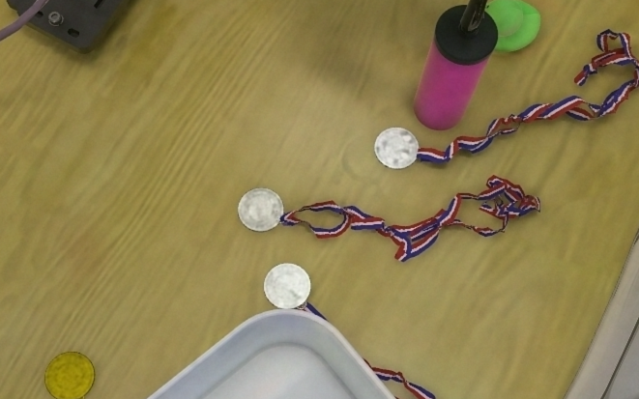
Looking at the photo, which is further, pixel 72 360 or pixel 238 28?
pixel 238 28

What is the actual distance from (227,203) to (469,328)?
0.693 ft

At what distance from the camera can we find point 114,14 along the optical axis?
75.8 cm

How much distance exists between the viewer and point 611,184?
29.86 inches

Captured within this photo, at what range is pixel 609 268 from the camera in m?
0.736

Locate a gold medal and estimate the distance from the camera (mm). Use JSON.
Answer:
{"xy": [62, 379], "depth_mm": 691}

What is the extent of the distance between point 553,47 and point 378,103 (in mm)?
159

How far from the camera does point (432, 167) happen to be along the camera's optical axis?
758 mm

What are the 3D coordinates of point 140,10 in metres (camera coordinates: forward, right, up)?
(0.794, -0.151, 0.160)

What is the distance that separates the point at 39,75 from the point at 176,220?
171 millimetres

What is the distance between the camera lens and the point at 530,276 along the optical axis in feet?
2.400

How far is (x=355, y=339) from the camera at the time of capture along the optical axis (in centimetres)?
71.1

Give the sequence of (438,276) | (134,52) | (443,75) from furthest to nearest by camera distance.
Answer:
(134,52) > (438,276) > (443,75)

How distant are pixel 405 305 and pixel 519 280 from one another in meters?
0.092

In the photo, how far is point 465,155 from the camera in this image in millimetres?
762

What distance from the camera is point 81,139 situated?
755 mm

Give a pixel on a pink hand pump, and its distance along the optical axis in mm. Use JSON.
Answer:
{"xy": [443, 99], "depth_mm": 711}

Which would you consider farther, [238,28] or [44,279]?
[238,28]

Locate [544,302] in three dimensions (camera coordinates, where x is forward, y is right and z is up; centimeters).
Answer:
(72.5, 17.4, -8.0)
